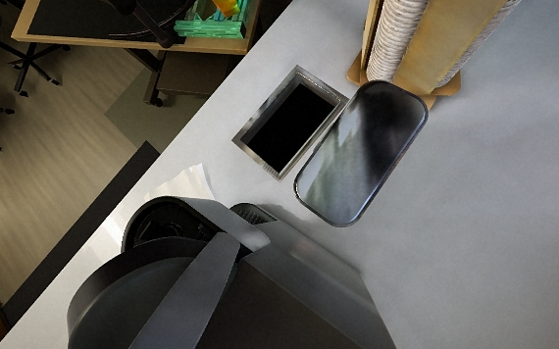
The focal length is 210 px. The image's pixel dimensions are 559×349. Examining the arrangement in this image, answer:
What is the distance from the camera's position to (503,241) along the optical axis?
42.3 cm

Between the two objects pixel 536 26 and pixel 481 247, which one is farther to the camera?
pixel 536 26

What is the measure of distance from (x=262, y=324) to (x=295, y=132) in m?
0.95

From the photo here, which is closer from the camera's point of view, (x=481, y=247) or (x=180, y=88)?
(x=481, y=247)

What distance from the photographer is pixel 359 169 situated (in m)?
0.31

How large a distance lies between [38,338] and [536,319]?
1202 mm

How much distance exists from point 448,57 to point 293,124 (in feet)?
2.20

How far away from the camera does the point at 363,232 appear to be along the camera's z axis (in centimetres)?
48.9

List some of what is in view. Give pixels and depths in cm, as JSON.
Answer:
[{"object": "steel container", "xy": [334, 170], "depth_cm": 31.8}]

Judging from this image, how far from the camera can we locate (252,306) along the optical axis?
0.668ft

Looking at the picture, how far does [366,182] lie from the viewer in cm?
30.4

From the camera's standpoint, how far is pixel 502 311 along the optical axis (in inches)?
15.91

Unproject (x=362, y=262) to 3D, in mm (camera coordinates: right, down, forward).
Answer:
(190, 198, 479)

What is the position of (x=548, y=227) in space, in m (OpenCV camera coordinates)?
(0.548, 0.108, 0.409)

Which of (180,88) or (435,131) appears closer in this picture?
(435,131)

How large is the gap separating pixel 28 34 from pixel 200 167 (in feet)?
4.00

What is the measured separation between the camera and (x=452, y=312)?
42.3 cm

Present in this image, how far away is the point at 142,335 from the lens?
11.3 cm
